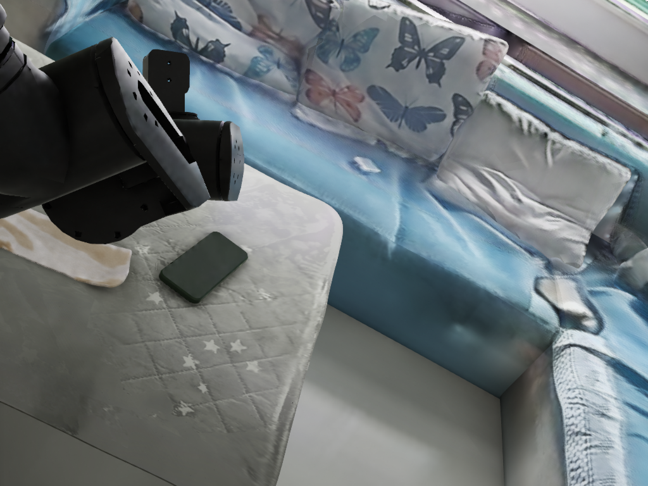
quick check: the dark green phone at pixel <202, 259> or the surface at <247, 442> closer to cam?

The surface at <247, 442>

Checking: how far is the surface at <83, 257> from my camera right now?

96.3 cm

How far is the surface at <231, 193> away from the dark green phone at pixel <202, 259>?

35.9 cm

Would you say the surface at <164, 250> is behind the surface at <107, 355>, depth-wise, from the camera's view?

Yes

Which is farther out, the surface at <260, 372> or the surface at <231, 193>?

The surface at <260, 372>

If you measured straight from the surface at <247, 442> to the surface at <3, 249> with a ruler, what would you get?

37.6 cm

